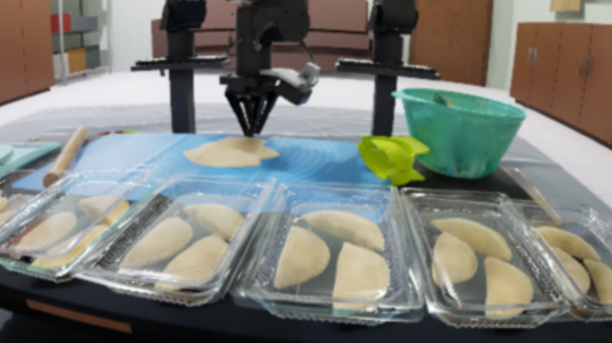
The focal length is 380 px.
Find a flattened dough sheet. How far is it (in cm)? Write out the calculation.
Position in the image: (235, 154)
Endpoints: (184, 151), (276, 151)
Apparent size = 276 - 184 = 92 px
Actual size ≈ 14.0 cm
Depth = focal length · actual size / apparent size = 380 · 14.0 / 92 = 57.8 cm
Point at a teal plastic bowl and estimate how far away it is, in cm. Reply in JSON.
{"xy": [457, 146], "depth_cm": 44.9}
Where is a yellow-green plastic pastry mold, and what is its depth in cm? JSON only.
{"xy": [401, 170], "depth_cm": 44.7}
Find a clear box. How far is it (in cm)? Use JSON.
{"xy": [210, 217], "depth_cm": 32.8}
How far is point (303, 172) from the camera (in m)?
0.492
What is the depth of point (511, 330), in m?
0.228
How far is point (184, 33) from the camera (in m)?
0.724
